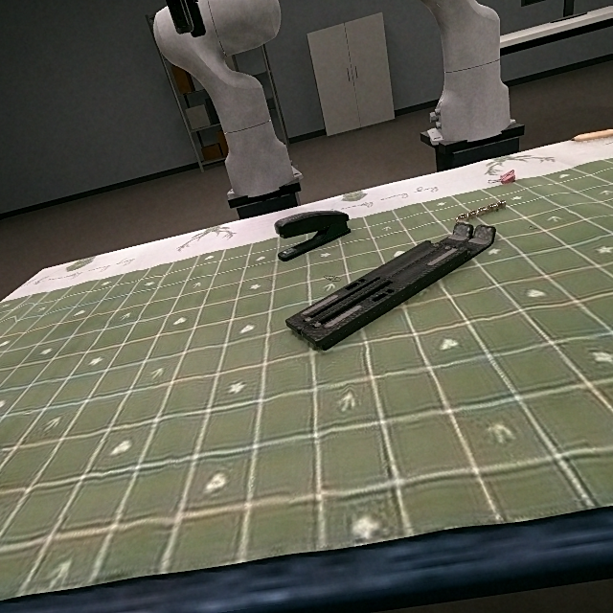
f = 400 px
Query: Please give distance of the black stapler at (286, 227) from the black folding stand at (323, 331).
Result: 23.4 cm
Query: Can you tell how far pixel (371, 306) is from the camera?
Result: 40.4 cm
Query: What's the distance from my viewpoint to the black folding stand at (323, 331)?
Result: 38.7 cm
